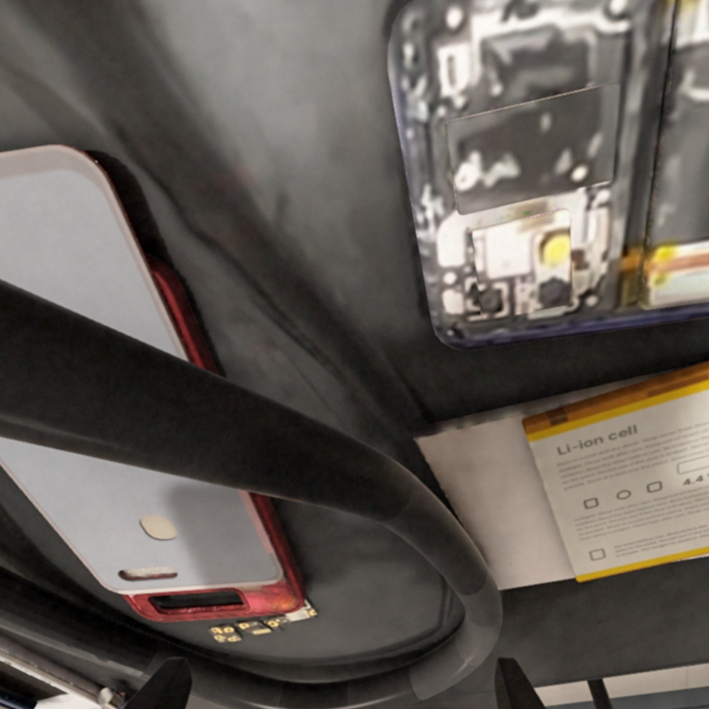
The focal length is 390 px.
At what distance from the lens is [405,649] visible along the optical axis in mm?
209

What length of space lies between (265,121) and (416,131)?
0.110 feet

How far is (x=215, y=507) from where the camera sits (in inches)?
5.64

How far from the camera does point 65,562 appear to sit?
0.604 feet

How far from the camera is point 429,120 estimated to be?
0.256 feet

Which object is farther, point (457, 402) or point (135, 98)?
point (457, 402)

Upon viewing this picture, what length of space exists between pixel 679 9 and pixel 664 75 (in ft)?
0.034

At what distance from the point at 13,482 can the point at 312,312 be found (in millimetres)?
134

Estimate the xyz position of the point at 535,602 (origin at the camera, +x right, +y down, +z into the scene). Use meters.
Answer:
(0.086, 0.115, 0.179)

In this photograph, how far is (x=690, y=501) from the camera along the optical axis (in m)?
0.124

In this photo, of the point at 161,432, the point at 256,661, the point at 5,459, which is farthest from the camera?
the point at 256,661

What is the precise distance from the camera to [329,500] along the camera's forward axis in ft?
0.259

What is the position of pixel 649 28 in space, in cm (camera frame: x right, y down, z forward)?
(5.6, -6.1, 6.6)

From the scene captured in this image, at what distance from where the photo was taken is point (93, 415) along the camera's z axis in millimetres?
48

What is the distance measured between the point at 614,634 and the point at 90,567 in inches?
9.50

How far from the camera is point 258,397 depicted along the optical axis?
67 mm

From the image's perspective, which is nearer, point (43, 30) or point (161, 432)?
point (161, 432)
